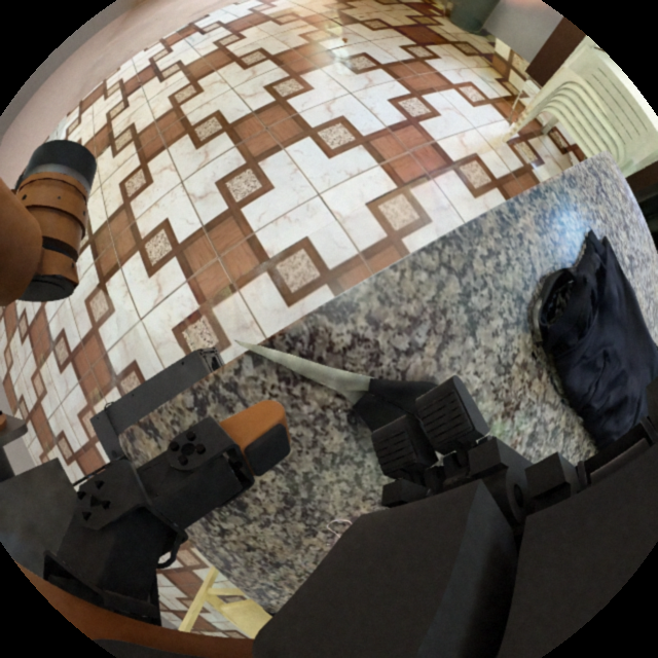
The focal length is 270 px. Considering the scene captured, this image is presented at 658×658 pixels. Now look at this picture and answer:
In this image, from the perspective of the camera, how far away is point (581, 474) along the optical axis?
20 mm

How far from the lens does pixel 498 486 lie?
0.089 ft

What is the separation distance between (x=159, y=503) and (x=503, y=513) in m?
0.102

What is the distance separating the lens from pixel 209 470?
0.276ft

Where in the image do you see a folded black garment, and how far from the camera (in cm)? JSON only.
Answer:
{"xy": [595, 338], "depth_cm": 18.9}

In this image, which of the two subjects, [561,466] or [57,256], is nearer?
[561,466]

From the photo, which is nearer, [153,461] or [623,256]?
[153,461]

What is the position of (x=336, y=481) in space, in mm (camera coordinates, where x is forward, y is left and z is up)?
(219, -7, -139)

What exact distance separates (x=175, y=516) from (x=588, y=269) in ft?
1.274

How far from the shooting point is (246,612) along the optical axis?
2.102 feet

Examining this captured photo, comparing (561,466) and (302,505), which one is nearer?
(561,466)

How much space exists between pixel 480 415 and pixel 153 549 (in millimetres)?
156

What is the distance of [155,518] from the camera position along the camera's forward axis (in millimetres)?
75

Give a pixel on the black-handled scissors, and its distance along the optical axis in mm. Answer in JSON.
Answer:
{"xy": [360, 390], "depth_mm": 213}

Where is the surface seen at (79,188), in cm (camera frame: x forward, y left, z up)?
(16.6, 25.9, 14.6)

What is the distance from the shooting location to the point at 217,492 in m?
0.091

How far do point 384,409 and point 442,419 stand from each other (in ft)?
0.336

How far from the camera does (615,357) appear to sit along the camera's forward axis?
0.192 meters

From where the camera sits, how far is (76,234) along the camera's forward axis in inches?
6.89
